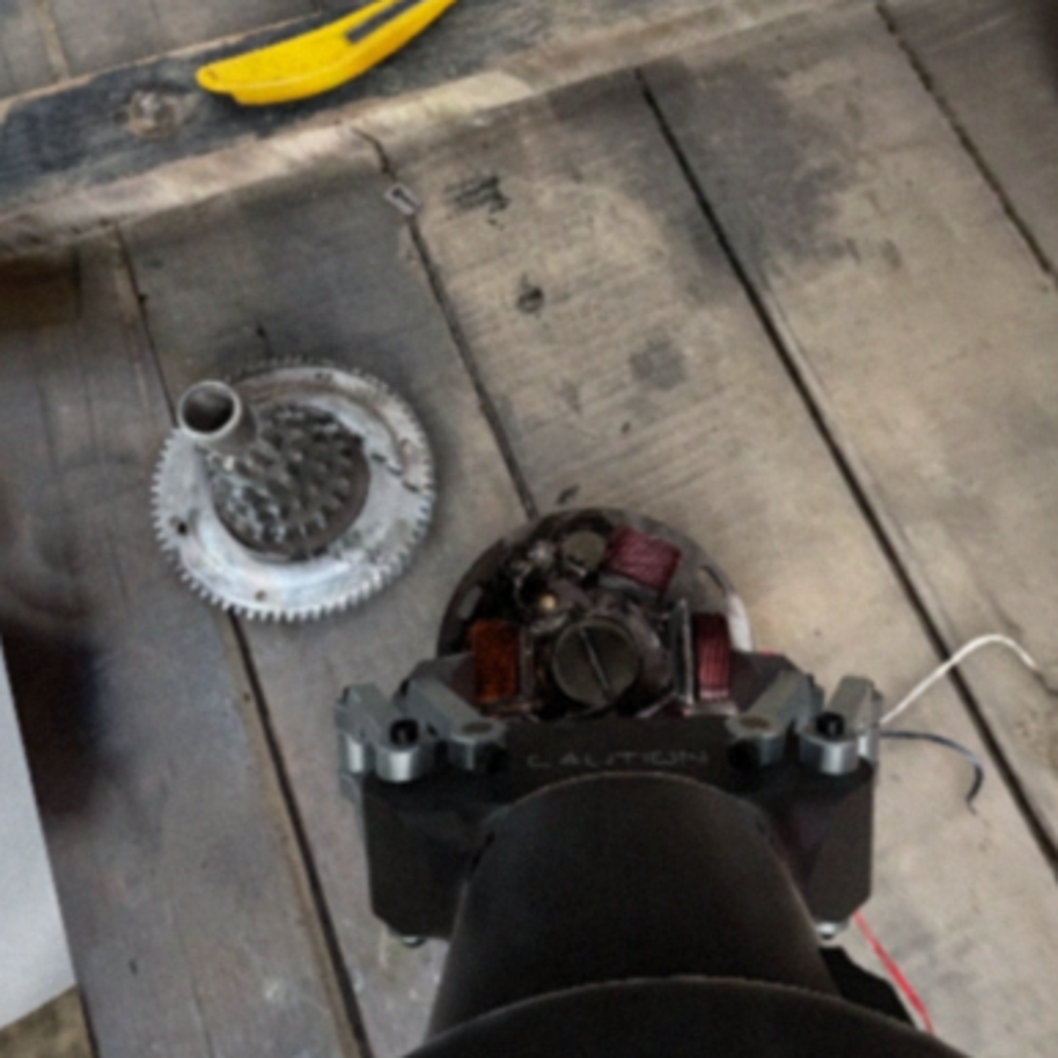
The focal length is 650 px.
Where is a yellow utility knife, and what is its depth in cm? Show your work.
Pixel: (402, 15)
Edge pixels: (214, 101), (453, 1)
Size in pixels = √((453 − 214)² + (101 − 1)²) = 259 px
Actual size ≈ 12.8 cm
Depth = focal length × actual size ÷ size in pixels = 650 × 12.8 ÷ 259 = 32.1 cm
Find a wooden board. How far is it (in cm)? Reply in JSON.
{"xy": [627, 6], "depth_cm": 33.6}
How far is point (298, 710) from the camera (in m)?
0.28
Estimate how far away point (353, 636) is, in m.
0.28
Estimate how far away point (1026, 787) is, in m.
0.27
